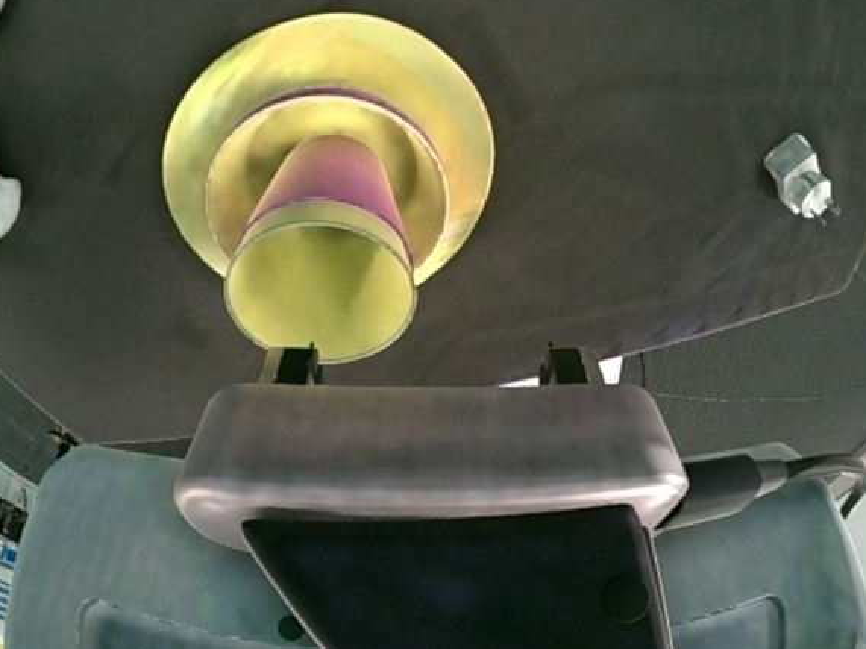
how far in front of the tool tip is the yellow cup seen at column 349, row 261, along the approach
Report lengths in centimeters.

10.1 centimetres.

I need to line up with the yellow cup seen at column 349, row 261. How far sideways, in centimeters?

4.2 centimetres left.

Say which of the white plug adapter and the spot at column 431, row 126 is closer to the gripper's fingertips.

The spot at column 431, row 126.

Is the closest approach of the TCP's axis to the purple cup seen at column 338, row 178 within 2 centimetres? (yes/no)

No.

How far do the arm's fingertips sit from the spot at column 663, row 294, in centimeters?

31.3 centimetres.

Sideways adjustment for the spot at column 351, row 348, in centimeters?

3.5 centimetres left.

